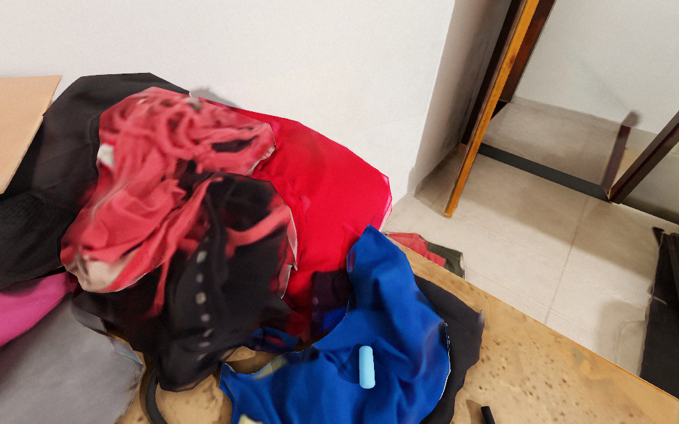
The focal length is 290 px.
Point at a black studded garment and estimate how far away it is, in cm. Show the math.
Location: (187, 339)
Opposite edges: (149, 356), (294, 225)
Size in pixels = sqrt((294 - 149)**2 + (356 - 225)**2) = 195 px
True size ~ 14.7 cm
Depth = focal length * true size / size in pixels = 290 * 14.7 / 195 = 21.9 cm
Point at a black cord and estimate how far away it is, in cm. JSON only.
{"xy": [154, 413], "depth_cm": 20.6}
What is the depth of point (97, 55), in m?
0.372
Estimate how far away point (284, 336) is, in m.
0.246
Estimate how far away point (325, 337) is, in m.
0.204
